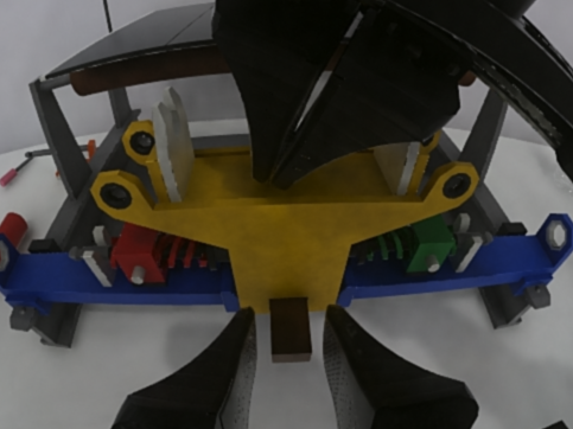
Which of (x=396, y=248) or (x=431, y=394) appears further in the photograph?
(x=396, y=248)

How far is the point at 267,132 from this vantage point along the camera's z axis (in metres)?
0.084

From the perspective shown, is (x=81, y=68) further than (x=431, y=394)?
Yes

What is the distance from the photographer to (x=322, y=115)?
6.7 cm

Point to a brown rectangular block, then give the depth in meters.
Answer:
(291,331), 0.134 meters

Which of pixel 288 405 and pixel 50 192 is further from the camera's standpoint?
pixel 50 192

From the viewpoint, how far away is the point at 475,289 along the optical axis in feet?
0.707

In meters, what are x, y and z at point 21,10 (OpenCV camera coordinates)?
(-0.341, -0.285, 0.247)

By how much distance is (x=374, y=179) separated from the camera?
0.391 ft

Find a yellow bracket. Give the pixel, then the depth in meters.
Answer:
[305,228], 0.113 meters

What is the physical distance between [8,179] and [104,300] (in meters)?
0.346

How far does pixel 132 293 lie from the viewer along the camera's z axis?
14.5 cm

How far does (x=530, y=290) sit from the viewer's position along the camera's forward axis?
16.0 centimetres

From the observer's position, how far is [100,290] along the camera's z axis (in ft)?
0.476

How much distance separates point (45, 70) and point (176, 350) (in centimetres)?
41.9

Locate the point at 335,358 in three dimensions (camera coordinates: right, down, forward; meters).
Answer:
(0.016, 0.046, 0.093)

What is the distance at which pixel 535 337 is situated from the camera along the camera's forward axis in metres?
0.181

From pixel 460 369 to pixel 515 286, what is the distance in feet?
0.220

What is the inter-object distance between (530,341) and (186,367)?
250mm
